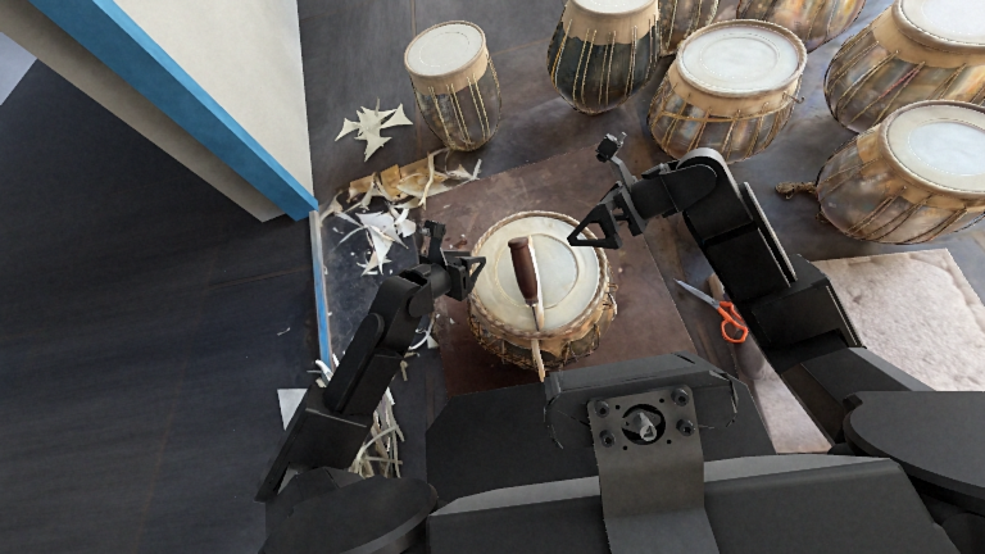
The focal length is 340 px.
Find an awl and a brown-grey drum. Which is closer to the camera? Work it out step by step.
Awl: at (526, 260), depth ≈ 57.8 cm
Brown-grey drum: at (929, 149), depth ≈ 71.0 cm
Comparison: 57.8 < 71.0
Closer to the camera: awl
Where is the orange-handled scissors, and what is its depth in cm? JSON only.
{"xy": [716, 303], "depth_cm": 86.6}
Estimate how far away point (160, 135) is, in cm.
98.4
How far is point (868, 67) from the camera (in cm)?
86.6
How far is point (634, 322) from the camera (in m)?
0.91
